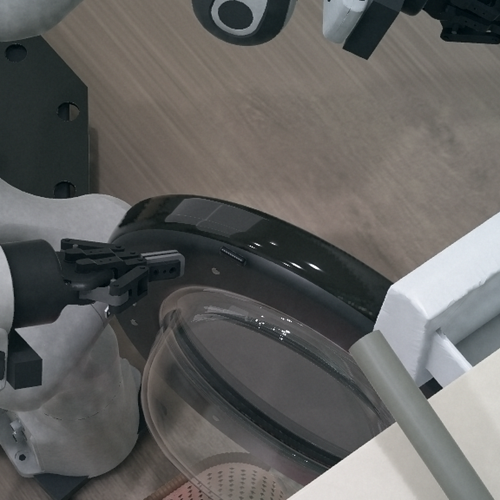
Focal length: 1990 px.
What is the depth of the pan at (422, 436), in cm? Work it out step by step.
Real size ≈ 2.5 cm
Edges: (404, 434), (436, 413)
Size in pixels = √((436 − 404)² + (434 − 413)²) = 38 px
Depth = focal length × real size ÷ size in pixels = 1990 × 2.5 ÷ 38 = 130.9 cm
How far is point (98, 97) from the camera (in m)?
2.600
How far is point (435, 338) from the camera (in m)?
1.575
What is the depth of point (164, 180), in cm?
254.8
